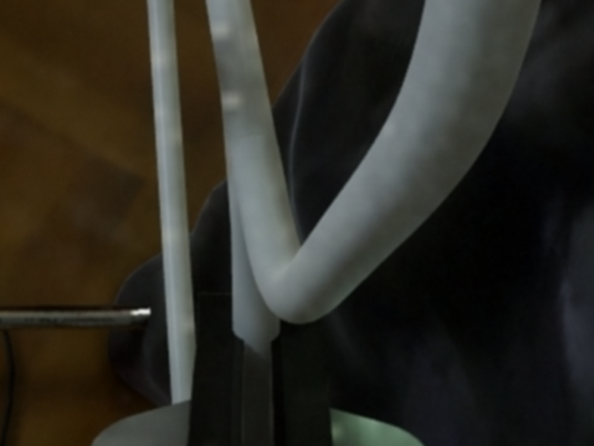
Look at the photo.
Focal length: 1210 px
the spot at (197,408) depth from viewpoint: 6 in
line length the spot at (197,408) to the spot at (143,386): 32 in
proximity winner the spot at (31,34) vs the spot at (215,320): the spot at (215,320)
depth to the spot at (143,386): 37 in
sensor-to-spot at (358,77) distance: 19 in
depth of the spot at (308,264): 4 in
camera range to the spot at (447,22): 3 in
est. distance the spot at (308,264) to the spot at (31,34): 38 in
